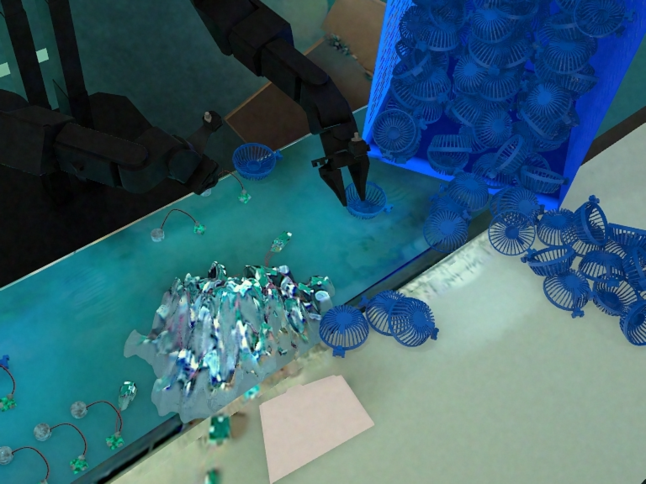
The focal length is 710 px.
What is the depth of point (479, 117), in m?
1.476
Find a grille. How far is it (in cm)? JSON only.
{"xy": [611, 305], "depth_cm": 131.3}
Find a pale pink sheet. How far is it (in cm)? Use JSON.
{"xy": [303, 424], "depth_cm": 111.0}
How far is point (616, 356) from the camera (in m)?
1.260
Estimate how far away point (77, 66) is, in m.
1.657
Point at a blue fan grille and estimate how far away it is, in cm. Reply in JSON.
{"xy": [370, 211], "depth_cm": 141.7}
